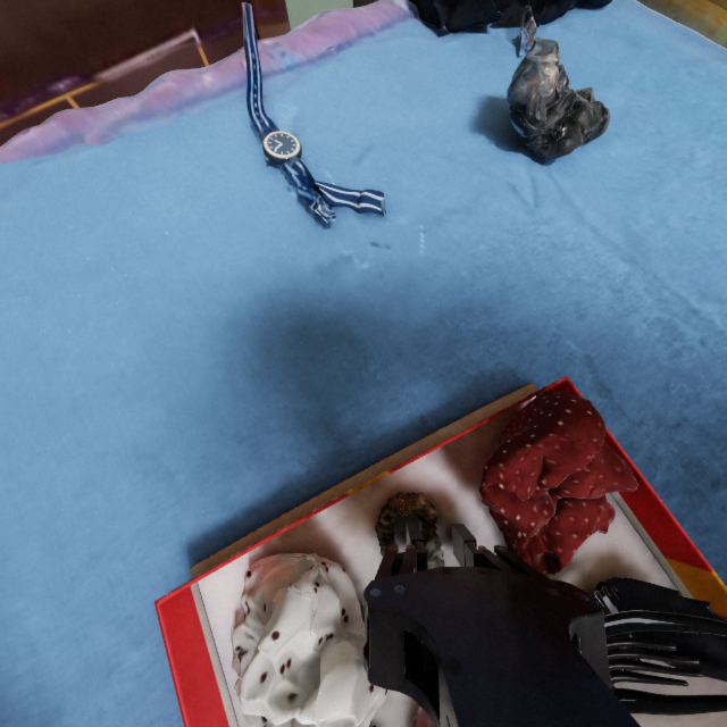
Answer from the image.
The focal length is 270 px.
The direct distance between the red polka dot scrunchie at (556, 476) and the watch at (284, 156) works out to 34.1 cm.
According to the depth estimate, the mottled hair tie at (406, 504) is 16.9 cm from the camera.
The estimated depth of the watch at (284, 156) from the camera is 26.4 cm.
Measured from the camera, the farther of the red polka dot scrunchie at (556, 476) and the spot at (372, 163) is the spot at (372, 163).
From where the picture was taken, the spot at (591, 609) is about 9.6 cm away.
